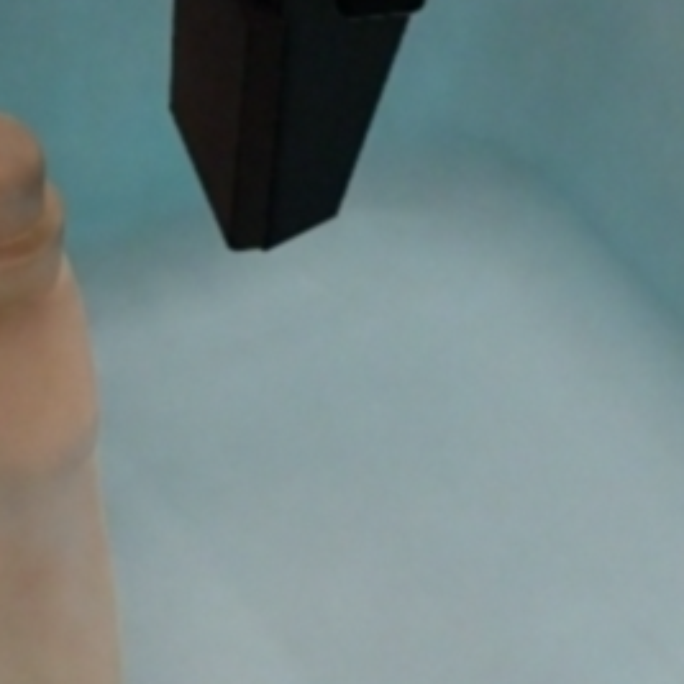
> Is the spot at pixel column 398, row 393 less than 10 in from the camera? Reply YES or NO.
NO
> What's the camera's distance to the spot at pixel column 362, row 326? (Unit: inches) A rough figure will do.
27 in
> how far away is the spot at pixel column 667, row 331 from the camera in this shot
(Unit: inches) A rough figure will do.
27 in
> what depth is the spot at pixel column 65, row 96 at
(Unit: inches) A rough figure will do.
26 in
